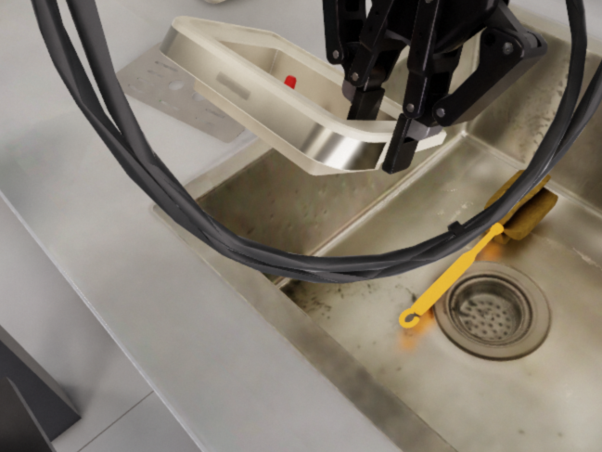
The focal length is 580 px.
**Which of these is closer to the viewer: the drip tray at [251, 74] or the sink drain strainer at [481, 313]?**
drip tray

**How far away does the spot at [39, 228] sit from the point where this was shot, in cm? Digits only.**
46.5

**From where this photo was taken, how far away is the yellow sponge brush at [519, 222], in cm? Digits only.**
59.9

